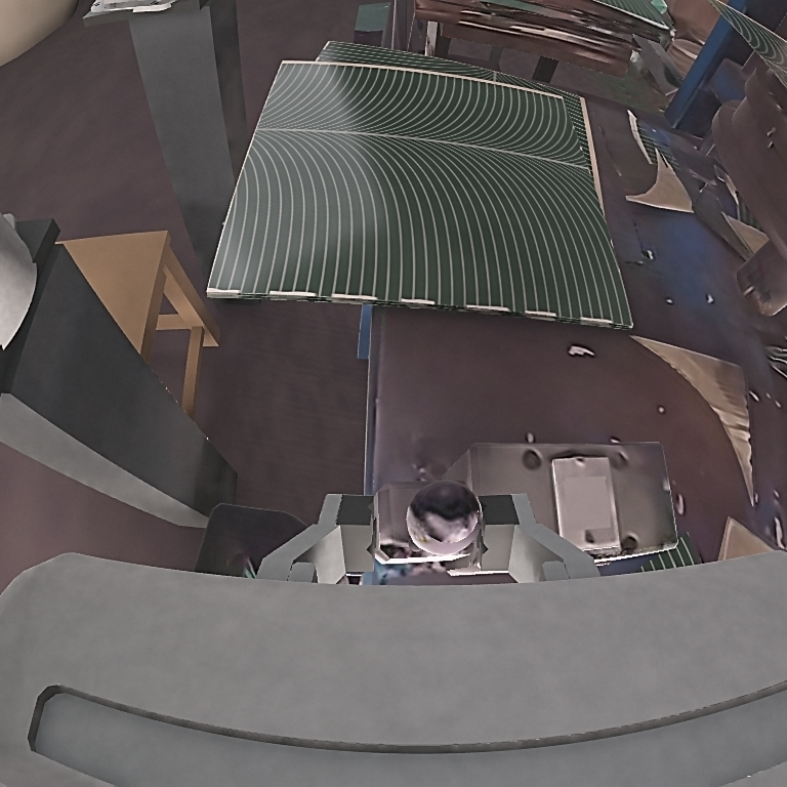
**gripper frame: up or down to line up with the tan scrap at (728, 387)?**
down

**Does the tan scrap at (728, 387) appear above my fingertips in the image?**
yes

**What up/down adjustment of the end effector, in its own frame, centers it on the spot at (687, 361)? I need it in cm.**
down: 3.9 cm

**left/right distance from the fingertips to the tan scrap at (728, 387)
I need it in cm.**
right: 30.0 cm

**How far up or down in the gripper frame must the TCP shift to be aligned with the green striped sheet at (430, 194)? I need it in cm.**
up: 9.7 cm

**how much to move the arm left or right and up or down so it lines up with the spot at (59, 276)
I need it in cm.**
left: 31.0 cm, up: 5.7 cm

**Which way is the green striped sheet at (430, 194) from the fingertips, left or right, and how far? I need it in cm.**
right: 0.9 cm

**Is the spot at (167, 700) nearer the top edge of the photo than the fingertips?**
no

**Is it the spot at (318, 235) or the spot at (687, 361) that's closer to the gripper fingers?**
the spot at (318, 235)

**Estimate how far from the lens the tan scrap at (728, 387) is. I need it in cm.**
40.6 cm

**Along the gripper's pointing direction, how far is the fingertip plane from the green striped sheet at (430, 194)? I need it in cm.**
34.0 cm

